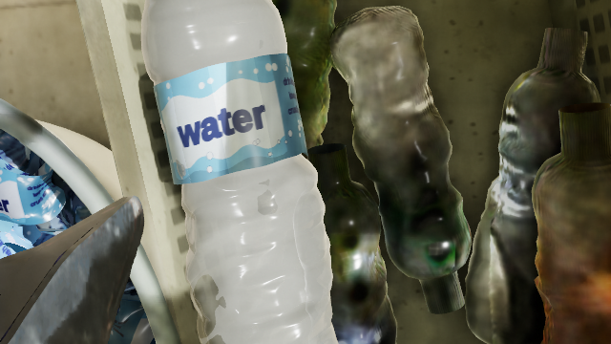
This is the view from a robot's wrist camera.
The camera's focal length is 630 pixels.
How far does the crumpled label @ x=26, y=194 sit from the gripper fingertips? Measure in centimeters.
34.9 cm
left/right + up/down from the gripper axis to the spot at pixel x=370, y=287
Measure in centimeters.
2.1 cm to the right, 19.6 cm down
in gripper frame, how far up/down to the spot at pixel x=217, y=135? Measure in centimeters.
7.6 cm down
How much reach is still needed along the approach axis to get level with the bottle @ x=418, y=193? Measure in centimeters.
25.4 cm
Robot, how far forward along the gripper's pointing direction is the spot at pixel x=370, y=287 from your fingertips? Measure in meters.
0.234 m
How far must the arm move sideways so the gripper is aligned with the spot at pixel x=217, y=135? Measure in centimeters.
7.2 cm to the left
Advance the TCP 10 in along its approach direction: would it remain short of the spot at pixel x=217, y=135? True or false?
False
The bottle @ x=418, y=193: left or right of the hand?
Right
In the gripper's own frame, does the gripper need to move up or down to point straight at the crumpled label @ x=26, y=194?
Down
